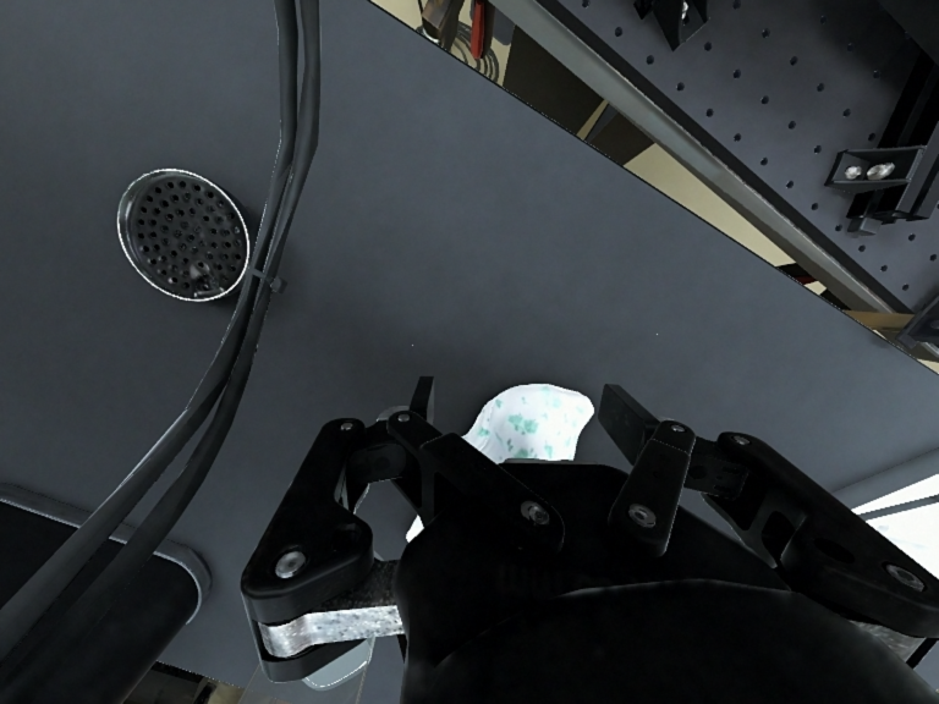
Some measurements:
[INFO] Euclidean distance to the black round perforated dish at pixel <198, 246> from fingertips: 9.7 inches
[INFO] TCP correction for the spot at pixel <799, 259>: Right 11.7 inches, up 2.4 inches
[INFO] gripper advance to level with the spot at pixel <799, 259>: 6.0 inches
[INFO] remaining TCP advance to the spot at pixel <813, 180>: 4.7 inches
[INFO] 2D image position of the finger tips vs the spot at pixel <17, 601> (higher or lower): Higher
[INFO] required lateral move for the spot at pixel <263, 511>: Left
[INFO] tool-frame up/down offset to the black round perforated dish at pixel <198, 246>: Up 2.9 inches
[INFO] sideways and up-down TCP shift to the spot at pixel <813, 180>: Right 10.0 inches, up 4.8 inches
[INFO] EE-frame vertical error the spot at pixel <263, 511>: Down 7.3 inches
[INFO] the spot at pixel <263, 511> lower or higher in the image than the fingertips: Lower
